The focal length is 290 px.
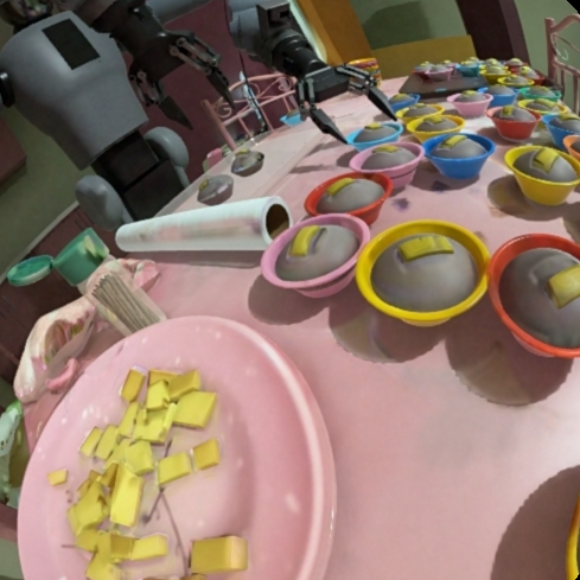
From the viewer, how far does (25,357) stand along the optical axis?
234 mm

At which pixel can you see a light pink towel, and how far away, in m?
(44,349), 0.242 m

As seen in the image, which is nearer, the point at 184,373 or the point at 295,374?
the point at 295,374

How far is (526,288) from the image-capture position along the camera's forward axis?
0.104m

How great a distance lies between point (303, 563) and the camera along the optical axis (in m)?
0.070

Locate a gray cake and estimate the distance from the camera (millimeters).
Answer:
(255, 161), 436 millimeters

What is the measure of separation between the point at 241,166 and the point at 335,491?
0.450m

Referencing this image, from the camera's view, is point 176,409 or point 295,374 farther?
point 176,409

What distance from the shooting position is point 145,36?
200 millimetres

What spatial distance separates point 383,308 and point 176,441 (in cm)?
13.6

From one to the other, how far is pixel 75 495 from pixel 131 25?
16.81 inches

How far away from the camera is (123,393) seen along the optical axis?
18.0 centimetres

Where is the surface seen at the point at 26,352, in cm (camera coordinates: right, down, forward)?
(-29.6, 7.2, 23.2)

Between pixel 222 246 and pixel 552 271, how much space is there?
0.845ft

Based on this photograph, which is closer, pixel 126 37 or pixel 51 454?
pixel 51 454

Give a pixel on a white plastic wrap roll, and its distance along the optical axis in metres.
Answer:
(224, 224), 0.253 metres

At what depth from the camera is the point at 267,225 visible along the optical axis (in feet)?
0.906

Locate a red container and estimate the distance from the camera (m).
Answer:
[569, 312], 0.086 m

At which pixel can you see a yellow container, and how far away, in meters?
(541, 171), 0.155 meters

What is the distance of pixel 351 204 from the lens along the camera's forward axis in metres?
0.218

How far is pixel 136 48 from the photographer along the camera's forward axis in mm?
208

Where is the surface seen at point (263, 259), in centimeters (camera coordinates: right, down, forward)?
(-1.8, -2.2, 20.7)
